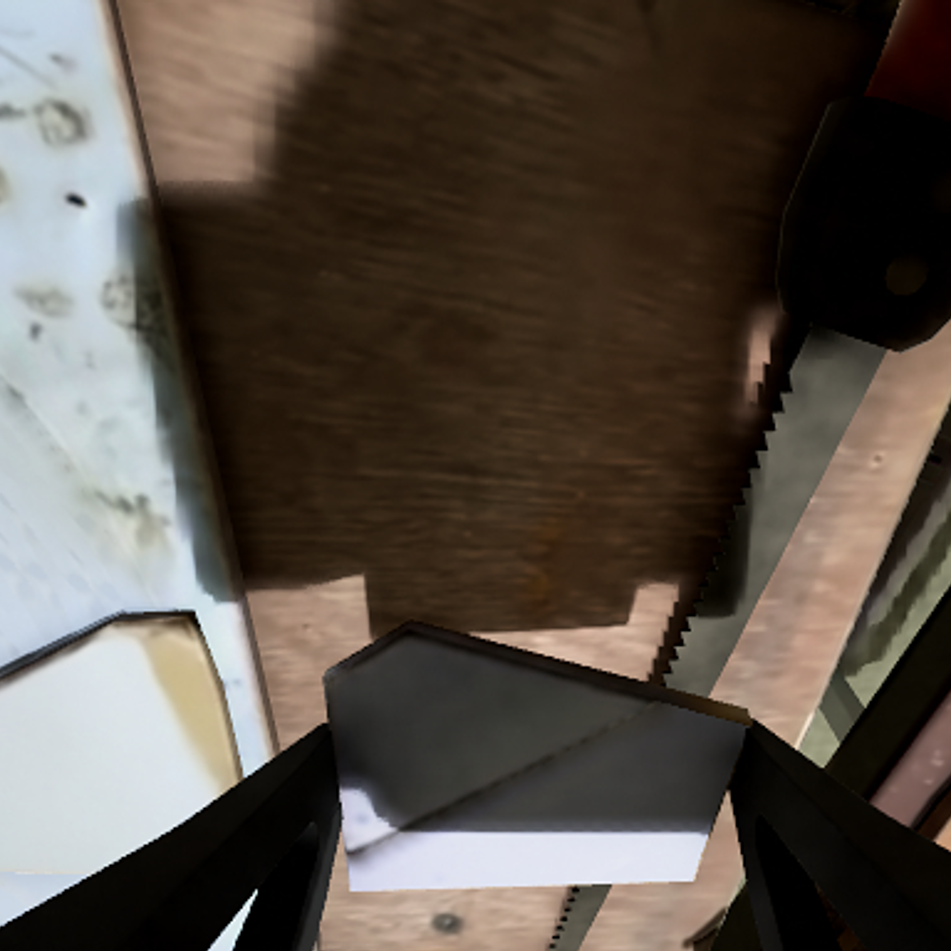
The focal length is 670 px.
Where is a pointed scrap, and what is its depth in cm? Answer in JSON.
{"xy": [432, 803], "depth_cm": 10.7}
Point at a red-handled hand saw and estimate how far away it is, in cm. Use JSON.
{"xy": [902, 179], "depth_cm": 10.3}
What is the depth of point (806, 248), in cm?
11.1
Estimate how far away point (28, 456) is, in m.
0.132
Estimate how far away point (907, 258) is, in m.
0.107
